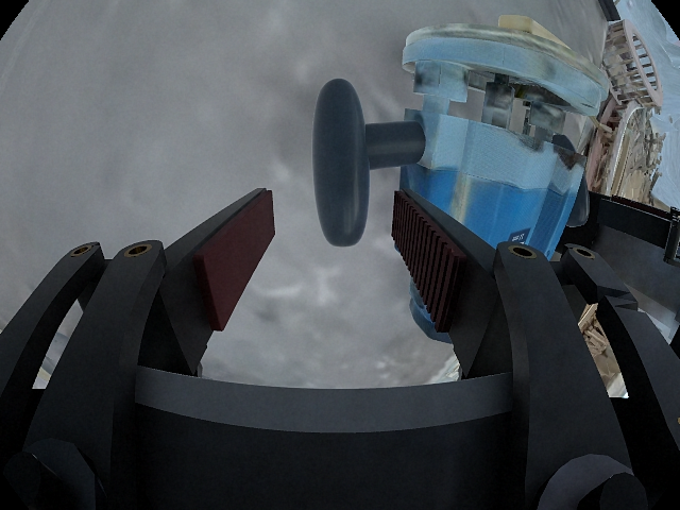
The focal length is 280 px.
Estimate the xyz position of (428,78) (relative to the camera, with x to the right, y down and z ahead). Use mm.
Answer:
(53, -105, 136)

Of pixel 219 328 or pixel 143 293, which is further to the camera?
pixel 219 328

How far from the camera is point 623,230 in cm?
14.9

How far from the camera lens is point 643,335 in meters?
0.02

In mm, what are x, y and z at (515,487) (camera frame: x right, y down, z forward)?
(12, 16, 11)

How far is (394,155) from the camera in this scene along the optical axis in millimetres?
156

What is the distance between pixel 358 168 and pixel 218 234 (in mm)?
97

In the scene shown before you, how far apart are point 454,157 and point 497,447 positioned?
170 mm

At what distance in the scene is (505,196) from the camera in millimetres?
155

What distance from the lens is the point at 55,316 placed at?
2.6 centimetres

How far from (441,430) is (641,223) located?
0.881 feet

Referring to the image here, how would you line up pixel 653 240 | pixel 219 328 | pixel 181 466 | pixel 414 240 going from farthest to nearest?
pixel 653 240 > pixel 414 240 > pixel 219 328 > pixel 181 466

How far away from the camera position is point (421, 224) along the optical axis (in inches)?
3.15

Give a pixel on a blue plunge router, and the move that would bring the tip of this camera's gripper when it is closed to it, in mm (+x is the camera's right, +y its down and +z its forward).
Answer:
(517,176), offset (116, -30, 22)

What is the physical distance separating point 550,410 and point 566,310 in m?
0.02

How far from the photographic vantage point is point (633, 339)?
0.02m

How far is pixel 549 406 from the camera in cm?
1.6

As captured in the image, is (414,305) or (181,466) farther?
(414,305)
